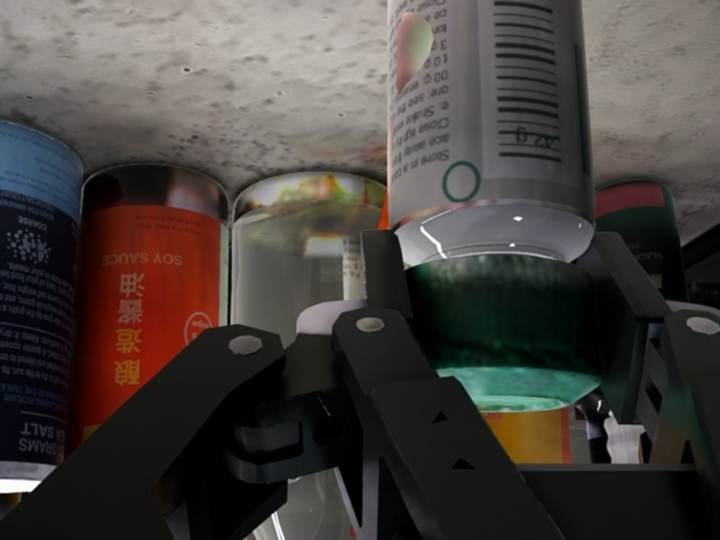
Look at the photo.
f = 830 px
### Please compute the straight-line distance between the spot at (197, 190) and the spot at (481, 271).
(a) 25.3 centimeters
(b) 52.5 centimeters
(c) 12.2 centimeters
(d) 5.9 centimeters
a

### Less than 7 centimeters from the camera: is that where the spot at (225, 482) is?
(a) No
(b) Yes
a

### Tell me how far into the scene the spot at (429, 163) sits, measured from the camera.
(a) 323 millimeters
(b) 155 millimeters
b

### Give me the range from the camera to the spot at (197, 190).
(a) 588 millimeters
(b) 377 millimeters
b

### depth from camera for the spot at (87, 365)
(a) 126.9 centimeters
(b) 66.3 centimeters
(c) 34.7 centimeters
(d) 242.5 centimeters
c

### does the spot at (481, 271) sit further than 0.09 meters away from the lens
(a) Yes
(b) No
a

